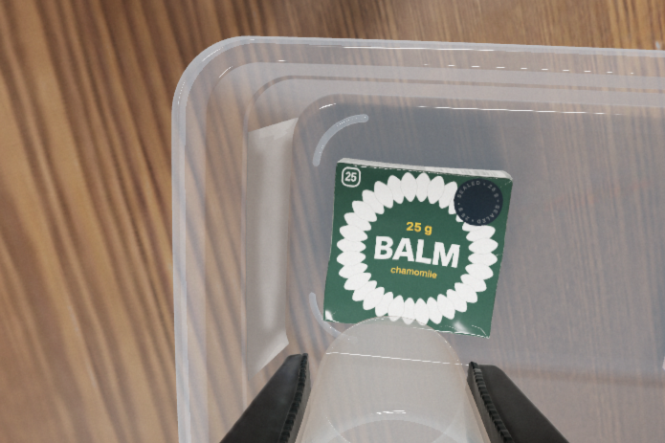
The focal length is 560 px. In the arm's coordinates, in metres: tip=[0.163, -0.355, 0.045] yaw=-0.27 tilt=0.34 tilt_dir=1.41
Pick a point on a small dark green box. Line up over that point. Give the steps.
Small dark green box: at (447, 280)
Where the gripper would land: (398, 246)
Gap right in the picture: about 0.018 m
Gap up in the picture: about -0.013 m
Picture right, in the arm's axes = (cos(yaw), sin(yaw)) = (cos(-0.27), sin(-0.27)) = (0.964, -0.267)
Picture up, in the arm's axes = (-sin(yaw), cos(yaw)) = (0.267, 0.964)
Move = gap right * picture right + gap up * picture up = 0.018 * (0.964, -0.267) + (-0.013) * (0.267, 0.964) = (0.014, -0.017) m
Goal = tip + move = (0.163, -0.355) + (0.014, -0.017) = (0.177, -0.372) m
Length of the move = sqrt(0.014^2 + (-0.017)^2) = 0.022 m
Already lined up (within 0.02 m)? 0.022 >= 0.02, so no
